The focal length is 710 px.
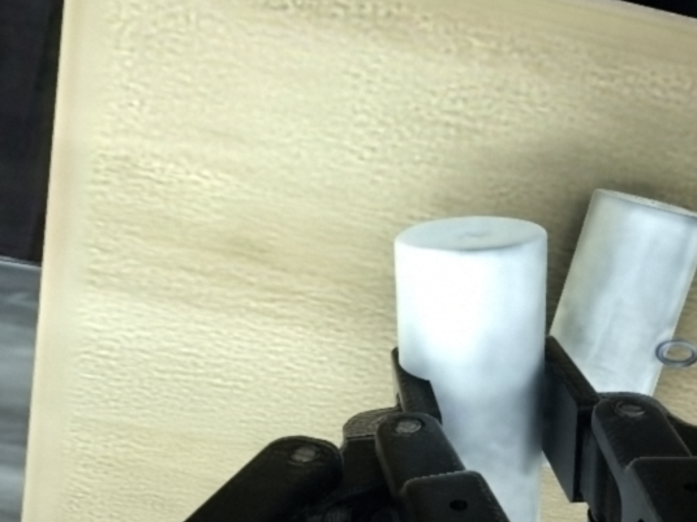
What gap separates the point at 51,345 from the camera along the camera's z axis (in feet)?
0.708

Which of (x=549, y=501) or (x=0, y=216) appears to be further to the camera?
(x=0, y=216)

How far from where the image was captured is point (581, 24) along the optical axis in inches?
7.75

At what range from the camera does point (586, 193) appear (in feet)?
0.686

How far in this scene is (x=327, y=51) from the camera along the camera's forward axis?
197mm

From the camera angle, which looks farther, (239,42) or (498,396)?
(239,42)

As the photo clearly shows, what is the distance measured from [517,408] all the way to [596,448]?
0.074 ft

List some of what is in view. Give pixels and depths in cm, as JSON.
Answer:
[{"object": "white cylinder", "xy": [629, 303], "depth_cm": 18.6}]

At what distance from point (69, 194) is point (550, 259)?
141 millimetres

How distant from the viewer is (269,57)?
19.7 cm

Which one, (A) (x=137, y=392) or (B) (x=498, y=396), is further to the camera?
(A) (x=137, y=392)

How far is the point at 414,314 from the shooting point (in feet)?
0.473

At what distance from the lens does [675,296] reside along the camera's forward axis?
0.187 meters

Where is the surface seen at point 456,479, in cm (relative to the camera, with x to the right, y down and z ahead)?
(1.5, 3.1, 9.9)

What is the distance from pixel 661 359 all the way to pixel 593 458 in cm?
7.3

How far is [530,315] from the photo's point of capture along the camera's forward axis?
0.142m

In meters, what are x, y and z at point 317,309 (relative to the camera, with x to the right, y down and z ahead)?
(-0.009, 0.015, 0.216)

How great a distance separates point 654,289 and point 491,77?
0.240ft
